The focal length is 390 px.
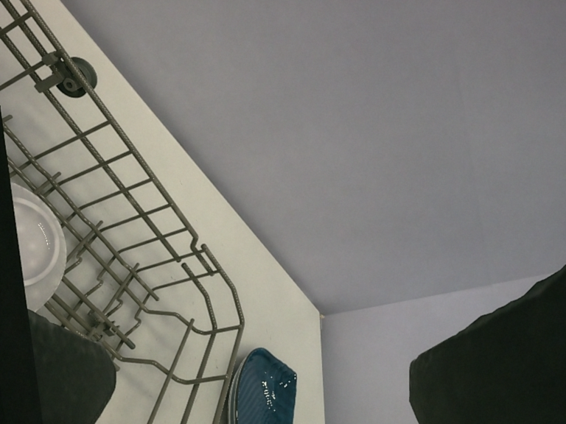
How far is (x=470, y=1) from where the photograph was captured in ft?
1.443

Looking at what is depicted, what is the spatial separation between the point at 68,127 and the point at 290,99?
279 millimetres

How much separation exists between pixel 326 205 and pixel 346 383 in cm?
45.6

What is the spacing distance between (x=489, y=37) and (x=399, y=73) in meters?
0.109

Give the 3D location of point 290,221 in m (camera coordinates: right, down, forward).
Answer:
(0.013, 0.017, 0.736)

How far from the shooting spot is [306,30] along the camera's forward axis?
469mm

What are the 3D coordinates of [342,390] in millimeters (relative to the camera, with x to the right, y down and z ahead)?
(136, 409, 890)

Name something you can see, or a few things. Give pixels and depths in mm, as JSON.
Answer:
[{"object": "grey wire dish rack", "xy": [68, 82], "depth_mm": 298}]

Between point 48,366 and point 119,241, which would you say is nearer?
point 48,366

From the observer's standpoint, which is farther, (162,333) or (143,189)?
(143,189)

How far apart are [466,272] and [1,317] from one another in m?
0.933

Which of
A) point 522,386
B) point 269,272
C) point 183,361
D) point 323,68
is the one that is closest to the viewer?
point 522,386

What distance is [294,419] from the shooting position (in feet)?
2.246

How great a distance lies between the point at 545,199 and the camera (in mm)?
672

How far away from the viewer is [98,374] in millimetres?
103

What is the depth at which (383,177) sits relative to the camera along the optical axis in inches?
25.36

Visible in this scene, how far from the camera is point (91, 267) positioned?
376 mm

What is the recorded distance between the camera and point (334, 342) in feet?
3.174
